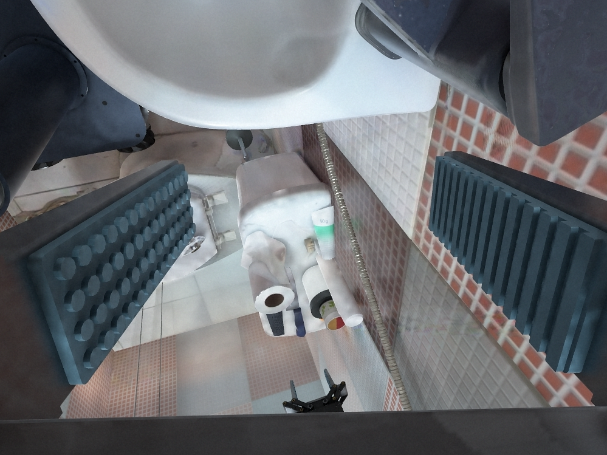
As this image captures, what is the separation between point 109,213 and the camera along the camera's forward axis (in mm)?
62

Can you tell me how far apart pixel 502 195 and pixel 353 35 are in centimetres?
28.4

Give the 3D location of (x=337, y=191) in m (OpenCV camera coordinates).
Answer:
(0.062, -0.066, 0.645)

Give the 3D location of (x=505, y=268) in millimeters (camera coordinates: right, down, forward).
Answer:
(38, 8, 66)

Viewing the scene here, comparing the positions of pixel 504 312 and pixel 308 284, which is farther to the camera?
pixel 308 284

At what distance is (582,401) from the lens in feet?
0.908

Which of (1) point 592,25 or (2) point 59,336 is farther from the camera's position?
(1) point 592,25

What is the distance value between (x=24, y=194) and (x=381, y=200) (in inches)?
58.00

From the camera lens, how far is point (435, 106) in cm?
36.8

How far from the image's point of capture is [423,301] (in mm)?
498

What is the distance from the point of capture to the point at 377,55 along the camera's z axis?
317mm

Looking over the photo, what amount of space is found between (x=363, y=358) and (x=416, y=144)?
645mm

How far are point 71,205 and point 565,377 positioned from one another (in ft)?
1.184

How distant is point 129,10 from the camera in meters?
0.288

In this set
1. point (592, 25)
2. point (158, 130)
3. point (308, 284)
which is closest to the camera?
point (592, 25)

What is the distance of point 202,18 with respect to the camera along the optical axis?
327 mm

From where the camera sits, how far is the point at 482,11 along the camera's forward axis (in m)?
0.185
